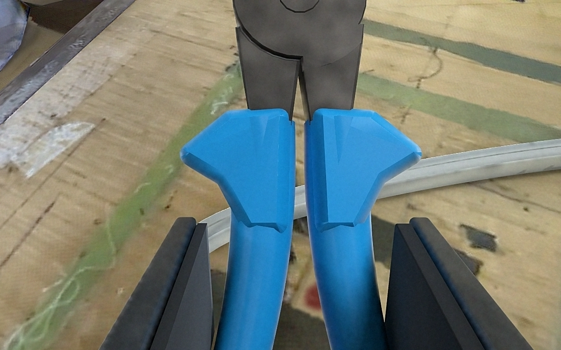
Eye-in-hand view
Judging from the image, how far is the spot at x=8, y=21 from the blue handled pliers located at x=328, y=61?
Looks like 72.7cm.
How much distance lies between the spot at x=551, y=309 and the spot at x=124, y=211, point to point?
My estimate is 19.0cm.
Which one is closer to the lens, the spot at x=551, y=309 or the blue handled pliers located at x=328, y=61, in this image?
The blue handled pliers located at x=328, y=61 is closest.
